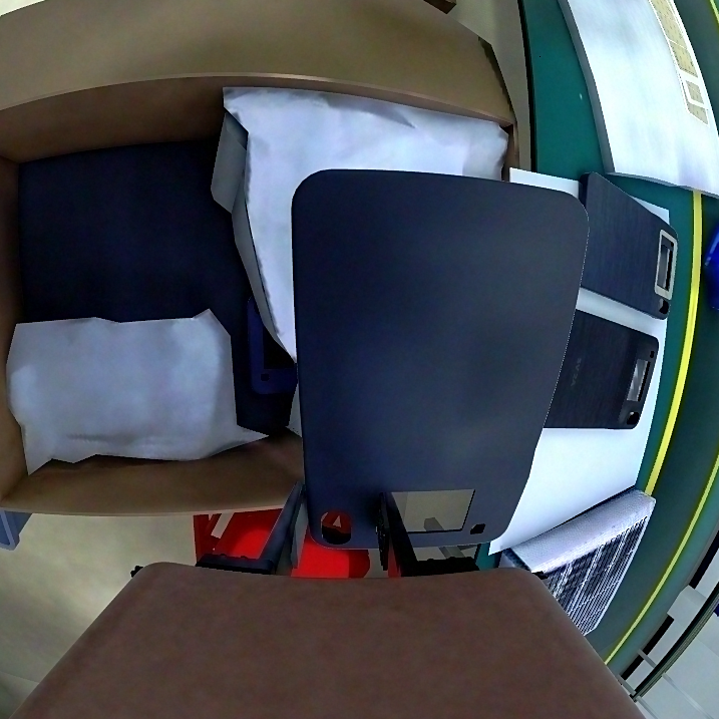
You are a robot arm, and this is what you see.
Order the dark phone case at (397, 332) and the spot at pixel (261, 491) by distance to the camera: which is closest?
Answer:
the dark phone case at (397, 332)
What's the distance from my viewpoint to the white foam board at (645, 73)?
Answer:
about 28.3cm
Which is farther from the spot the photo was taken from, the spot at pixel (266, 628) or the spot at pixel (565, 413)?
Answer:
the spot at pixel (565, 413)
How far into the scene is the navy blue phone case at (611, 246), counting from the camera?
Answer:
about 31.7cm
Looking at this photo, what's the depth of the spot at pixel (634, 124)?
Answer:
about 29.4cm
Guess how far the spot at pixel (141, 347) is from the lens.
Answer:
about 35.3cm
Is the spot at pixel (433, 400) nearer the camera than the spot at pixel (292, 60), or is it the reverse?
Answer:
the spot at pixel (433, 400)
